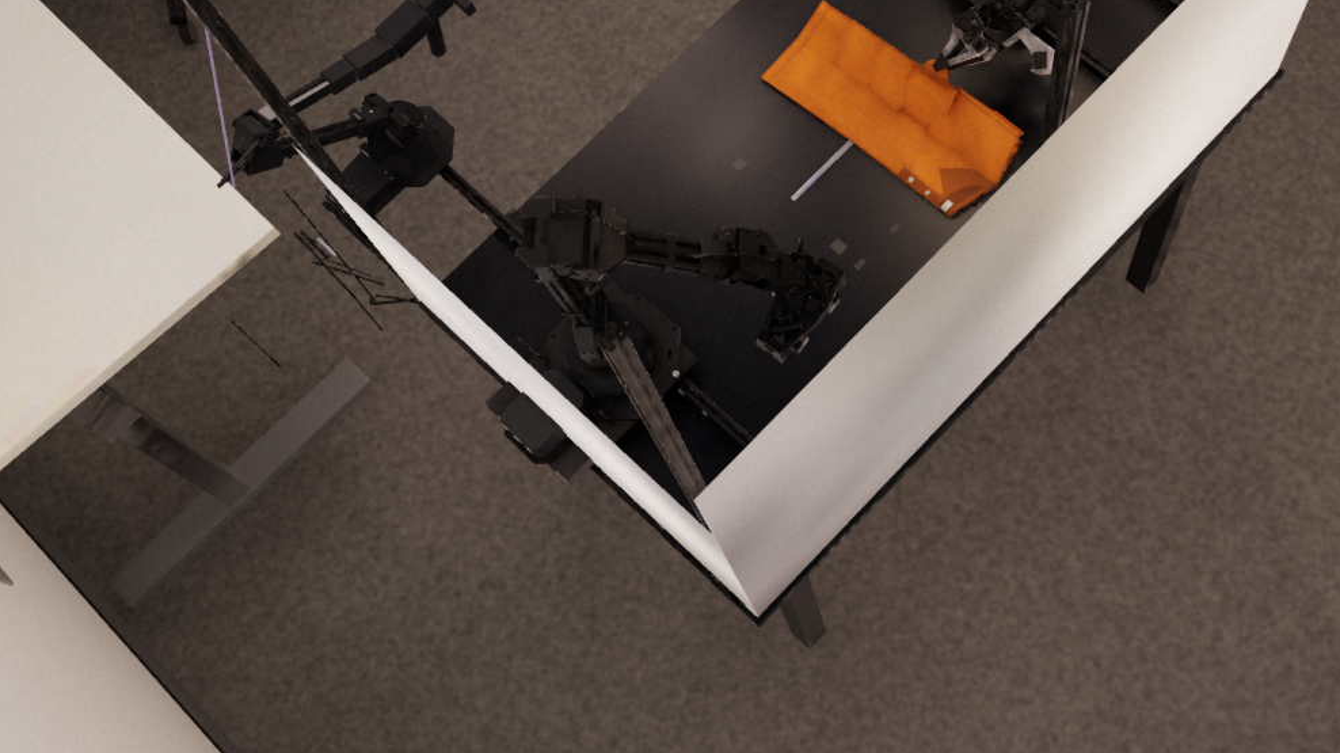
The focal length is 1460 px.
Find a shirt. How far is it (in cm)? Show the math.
Position in the image: (929, 136)
Edge pixels: (800, 33), (999, 180)
Size in pixels = sqrt((999 - 800)^2 + (180 - 33)^2) = 247 px
Actual size ≈ 42.1 cm
Distance = focal length * actual size / size in pixels = 1460 * 42.1 / 247 = 248.9 cm
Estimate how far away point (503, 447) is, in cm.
302.9
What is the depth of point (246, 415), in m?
3.096
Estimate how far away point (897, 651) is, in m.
2.834
